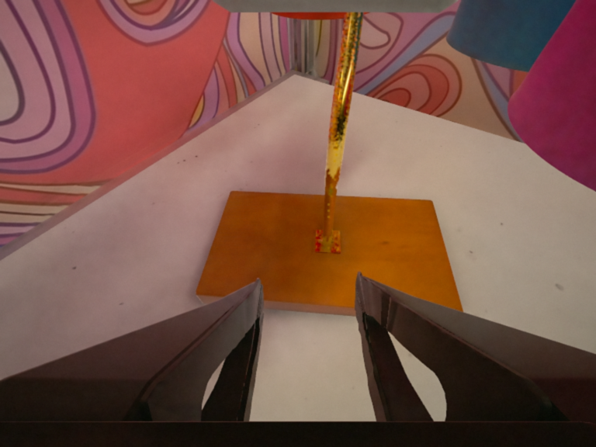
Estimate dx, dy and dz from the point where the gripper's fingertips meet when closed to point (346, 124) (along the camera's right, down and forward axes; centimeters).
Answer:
(1.8, -7.4, 1.9)

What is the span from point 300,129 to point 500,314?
1.044ft

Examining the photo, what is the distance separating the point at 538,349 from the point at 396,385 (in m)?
0.049

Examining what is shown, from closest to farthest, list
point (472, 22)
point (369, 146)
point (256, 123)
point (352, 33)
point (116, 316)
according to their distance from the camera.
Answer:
point (352, 33) → point (472, 22) → point (116, 316) → point (369, 146) → point (256, 123)

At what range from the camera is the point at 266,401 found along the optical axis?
0.194 metres

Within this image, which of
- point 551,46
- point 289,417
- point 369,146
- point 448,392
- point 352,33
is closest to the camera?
point 448,392

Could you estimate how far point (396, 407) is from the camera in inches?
2.90

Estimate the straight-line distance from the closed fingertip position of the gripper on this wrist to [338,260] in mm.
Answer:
135

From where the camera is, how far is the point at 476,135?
1.236ft

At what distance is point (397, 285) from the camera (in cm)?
22.2

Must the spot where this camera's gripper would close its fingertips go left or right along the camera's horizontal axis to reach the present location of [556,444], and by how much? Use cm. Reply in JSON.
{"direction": "right", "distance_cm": 1.9}

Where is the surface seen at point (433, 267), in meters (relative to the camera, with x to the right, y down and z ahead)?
(0.114, 0.037, 0.230)

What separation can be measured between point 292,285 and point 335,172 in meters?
0.115

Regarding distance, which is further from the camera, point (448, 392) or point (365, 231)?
point (365, 231)

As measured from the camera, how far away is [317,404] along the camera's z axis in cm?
19.2

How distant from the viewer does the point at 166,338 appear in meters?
0.044

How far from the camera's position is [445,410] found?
188 mm

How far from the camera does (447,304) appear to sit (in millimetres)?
210

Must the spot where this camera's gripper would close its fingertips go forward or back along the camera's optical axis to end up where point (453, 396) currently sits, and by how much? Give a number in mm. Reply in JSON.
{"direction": "back", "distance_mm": 63}

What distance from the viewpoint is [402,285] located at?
0.221 metres

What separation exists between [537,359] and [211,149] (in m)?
0.392

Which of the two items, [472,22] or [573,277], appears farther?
[573,277]

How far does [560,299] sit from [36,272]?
479 millimetres

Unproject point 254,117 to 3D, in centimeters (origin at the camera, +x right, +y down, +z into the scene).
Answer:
(-6.7, -16.4, 42.3)

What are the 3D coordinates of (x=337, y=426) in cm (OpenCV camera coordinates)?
(0.4, 1.9, 2.6)

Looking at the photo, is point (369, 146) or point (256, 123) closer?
point (369, 146)

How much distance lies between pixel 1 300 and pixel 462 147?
1.732 ft
